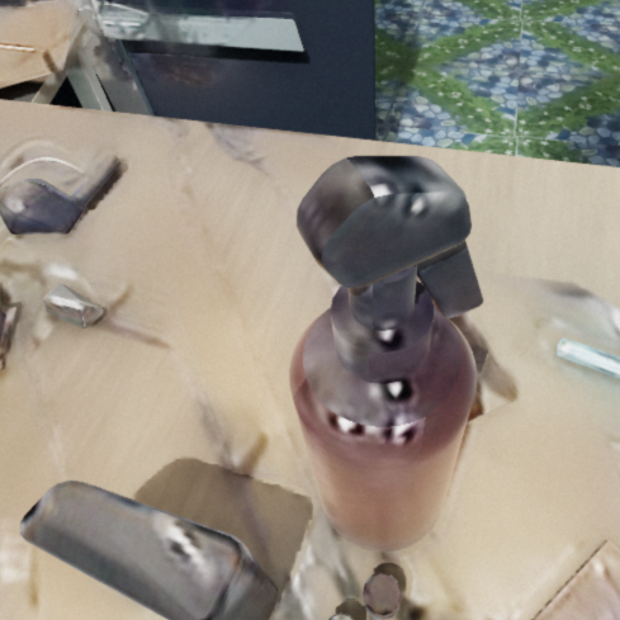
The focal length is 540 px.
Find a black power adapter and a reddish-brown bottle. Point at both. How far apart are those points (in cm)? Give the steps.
Black power adapter: at (133, 552), depth: about 18.1 cm
Reddish-brown bottle: at (411, 444), depth: about 15.6 cm
Offset in the image plane: about 10.0 cm
Depth offset = 18.1 - 15.6 = 2.5 cm
Distance = sqrt(offset in the image plane^2 + depth offset^2) = sqrt(10.0^2 + 2.5^2) = 10.3 cm
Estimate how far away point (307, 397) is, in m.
0.16
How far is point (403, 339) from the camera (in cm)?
14.3
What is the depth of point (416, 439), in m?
0.16
